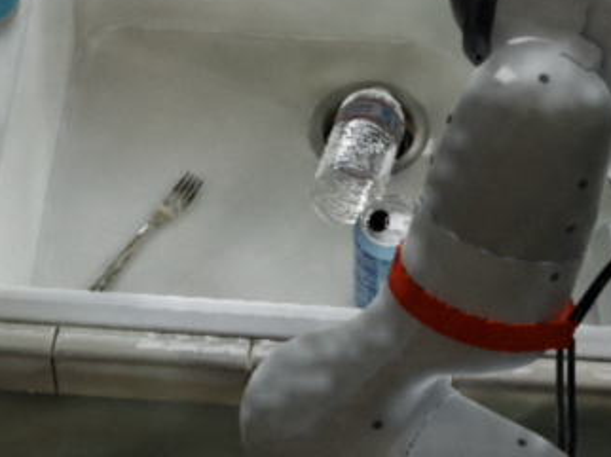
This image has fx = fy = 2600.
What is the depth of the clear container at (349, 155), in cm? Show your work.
True size ≈ 6.3 cm
Endpoints: (325, 147), (392, 170)
Apparent size = √((392 - 325)² + (170 - 147)²) = 71 px
Distance from the camera = focal length · true size / apparent size = 2600 · 6.3 / 71 = 230.7 cm
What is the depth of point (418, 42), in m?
2.495
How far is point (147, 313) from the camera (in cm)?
200.0
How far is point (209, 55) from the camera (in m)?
2.493
